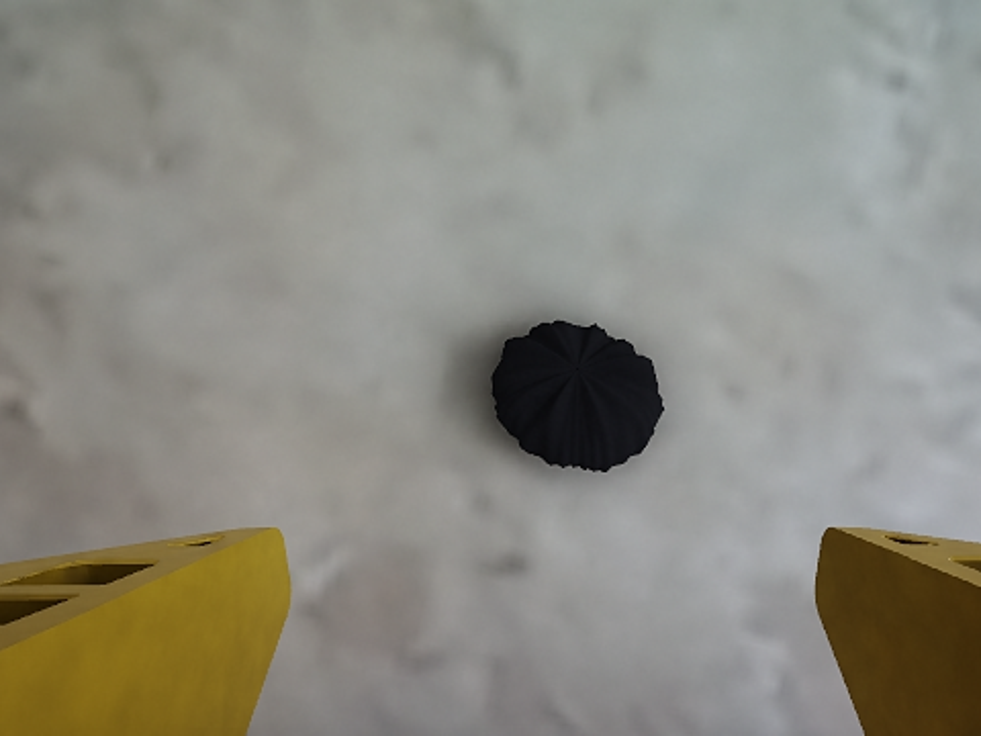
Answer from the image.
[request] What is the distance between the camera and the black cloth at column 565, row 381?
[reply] 19 centimetres
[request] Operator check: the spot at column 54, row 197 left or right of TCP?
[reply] Left
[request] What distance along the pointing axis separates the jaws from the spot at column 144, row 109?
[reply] 15 centimetres
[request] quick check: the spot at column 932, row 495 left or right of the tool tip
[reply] Right
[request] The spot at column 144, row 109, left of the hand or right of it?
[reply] Left
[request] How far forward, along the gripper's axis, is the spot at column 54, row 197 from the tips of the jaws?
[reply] 14 centimetres
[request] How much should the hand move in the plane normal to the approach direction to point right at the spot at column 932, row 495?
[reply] Right by 14 centimetres / down by 5 centimetres
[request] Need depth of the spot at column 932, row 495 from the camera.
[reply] 21 centimetres
